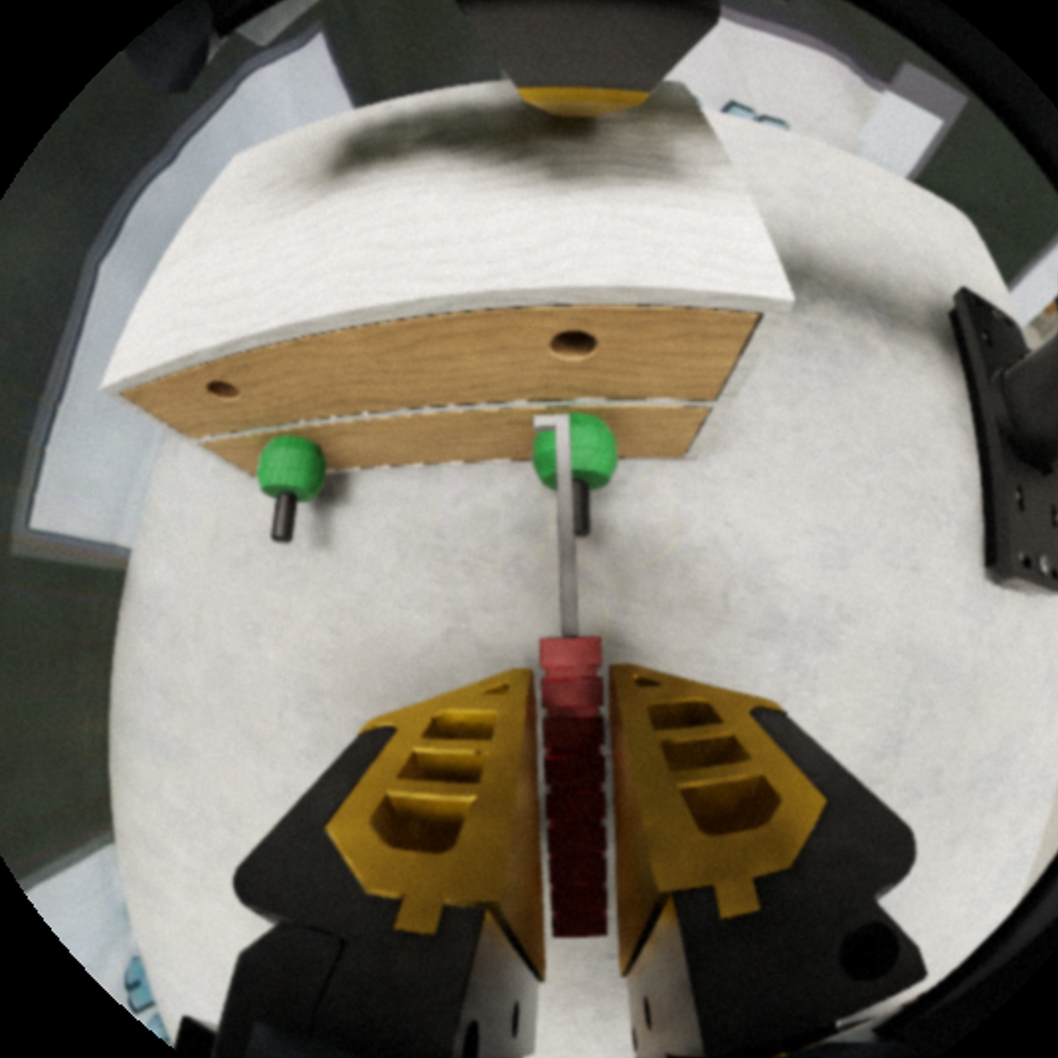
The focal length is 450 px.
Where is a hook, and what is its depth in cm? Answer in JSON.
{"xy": [576, 849], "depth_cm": 7.4}
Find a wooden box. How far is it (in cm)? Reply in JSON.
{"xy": [404, 295], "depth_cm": 8.6}
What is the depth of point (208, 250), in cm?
10.0
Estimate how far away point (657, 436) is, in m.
0.157
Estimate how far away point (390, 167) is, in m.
0.102
